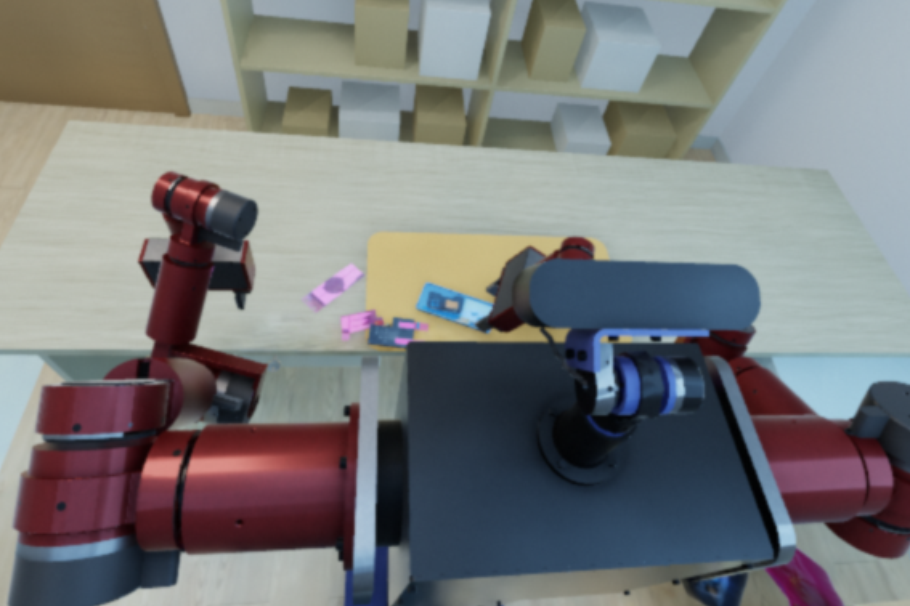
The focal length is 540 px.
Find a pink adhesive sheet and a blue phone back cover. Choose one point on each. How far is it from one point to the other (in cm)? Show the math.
Pink adhesive sheet: pixel (328, 290), depth ≈ 113.4 cm
Blue phone back cover: pixel (467, 319), depth ≈ 113.8 cm
Difference in the image plane ≈ 29.9 cm
Depth difference = 113.8 − 113.4 = 0.4 cm
Total distance = √(difference in the image plane² + depth difference²) = √(29.9² + 0.4²) = 29.9 cm
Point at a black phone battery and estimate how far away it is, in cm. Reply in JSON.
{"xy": [400, 324], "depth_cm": 110.5}
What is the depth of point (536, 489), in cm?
42.1
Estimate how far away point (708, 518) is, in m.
0.427
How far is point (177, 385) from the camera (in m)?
0.571
